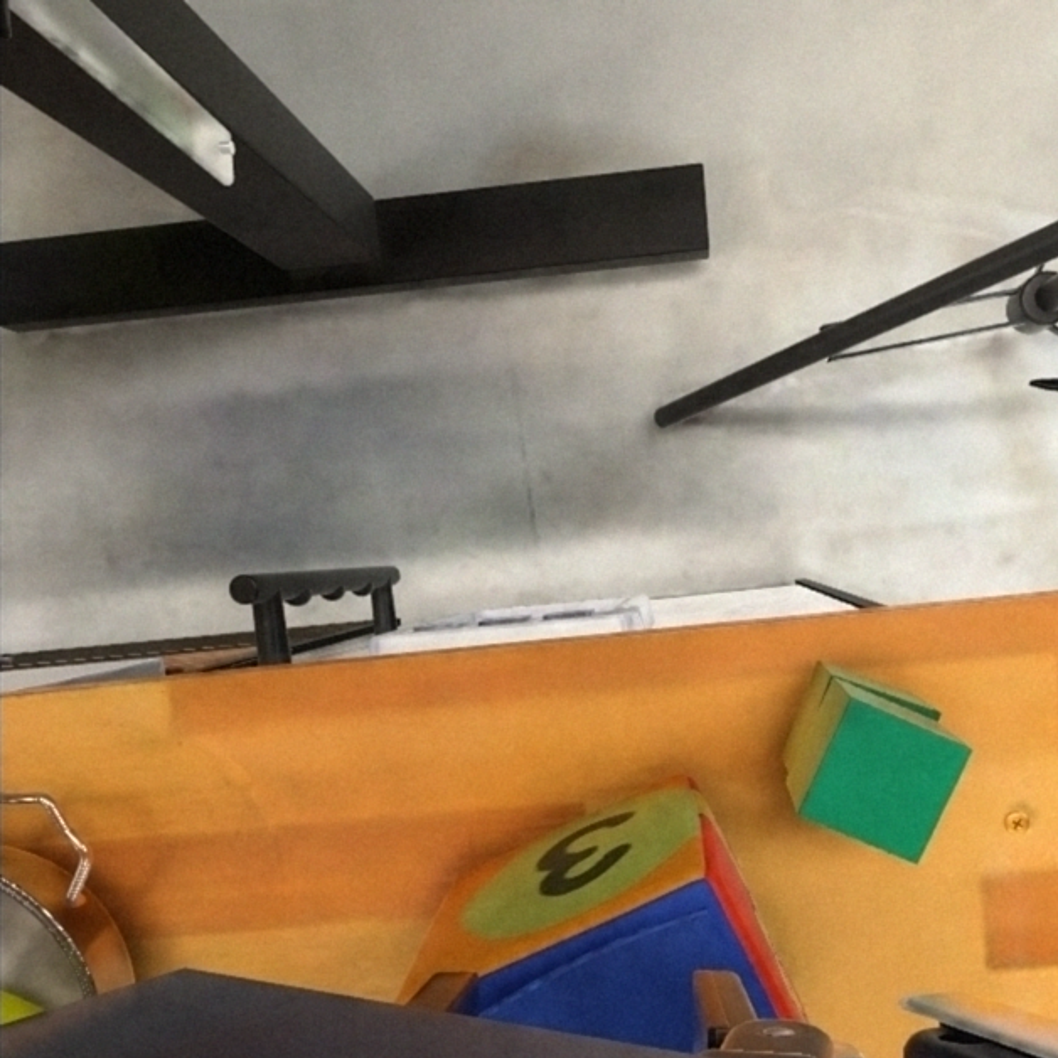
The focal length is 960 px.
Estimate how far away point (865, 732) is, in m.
0.211
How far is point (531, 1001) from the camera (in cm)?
19.4
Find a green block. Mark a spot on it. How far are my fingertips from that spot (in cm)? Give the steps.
Where the fingertips would meet: pixel (587, 1029), depth ≈ 15.0 cm
Green block: pixel (853, 748), depth ≈ 21.2 cm
Ahead = object depth - fingertip depth = 21.2 - 15.0 = 6.2 cm
Right of the fingertips ≈ 5.5 cm
Down from the fingertips ≈ -3.7 cm
Total distance = √(ahead² + right² + down²) = √(6.2² + 5.5² + (-3.7)²) = 9.1 cm
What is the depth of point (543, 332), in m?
0.824
